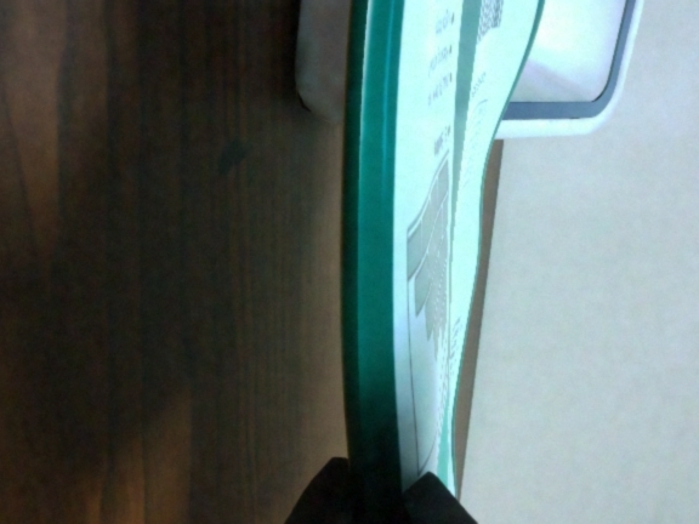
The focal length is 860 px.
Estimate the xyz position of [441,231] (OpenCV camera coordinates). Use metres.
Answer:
(0.016, -0.005, 0.152)

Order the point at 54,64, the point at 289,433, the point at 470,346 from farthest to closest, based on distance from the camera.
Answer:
the point at 470,346 → the point at 289,433 → the point at 54,64

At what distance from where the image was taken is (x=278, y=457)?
0.377 m

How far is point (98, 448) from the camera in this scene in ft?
0.869

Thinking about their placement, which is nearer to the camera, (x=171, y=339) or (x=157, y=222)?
(x=157, y=222)

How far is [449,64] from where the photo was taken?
5.81 inches

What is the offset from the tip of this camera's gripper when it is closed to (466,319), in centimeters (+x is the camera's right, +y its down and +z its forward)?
(3.1, -2.0, 10.7)

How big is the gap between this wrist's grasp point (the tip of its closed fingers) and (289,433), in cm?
24.4

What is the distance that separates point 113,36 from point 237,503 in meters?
0.207

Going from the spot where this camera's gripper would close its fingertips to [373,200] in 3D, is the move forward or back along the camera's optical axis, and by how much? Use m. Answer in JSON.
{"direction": "back", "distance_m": 0.042}

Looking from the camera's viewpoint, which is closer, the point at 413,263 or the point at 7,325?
the point at 413,263

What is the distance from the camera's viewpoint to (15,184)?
0.684ft

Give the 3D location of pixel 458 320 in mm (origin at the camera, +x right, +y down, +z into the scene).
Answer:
(30, 16, 240)

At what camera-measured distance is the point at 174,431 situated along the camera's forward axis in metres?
0.299

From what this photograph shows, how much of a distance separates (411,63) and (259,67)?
0.626ft

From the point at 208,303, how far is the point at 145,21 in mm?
102

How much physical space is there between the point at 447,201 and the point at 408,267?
0.049m

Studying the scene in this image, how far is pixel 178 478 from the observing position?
31.0 centimetres

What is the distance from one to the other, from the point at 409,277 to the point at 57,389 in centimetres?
16.0

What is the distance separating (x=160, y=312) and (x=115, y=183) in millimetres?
51

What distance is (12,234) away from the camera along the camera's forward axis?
0.212m

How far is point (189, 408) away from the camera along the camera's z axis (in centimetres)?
30.4

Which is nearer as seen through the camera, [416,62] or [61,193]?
[416,62]

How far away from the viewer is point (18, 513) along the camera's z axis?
241 millimetres

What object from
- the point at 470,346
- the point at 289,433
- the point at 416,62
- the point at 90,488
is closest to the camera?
the point at 416,62

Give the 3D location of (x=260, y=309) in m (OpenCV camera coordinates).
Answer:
(-0.034, 0.018, 0.328)

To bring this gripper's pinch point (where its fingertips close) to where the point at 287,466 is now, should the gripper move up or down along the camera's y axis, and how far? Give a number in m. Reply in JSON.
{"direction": "down", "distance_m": 0.056}
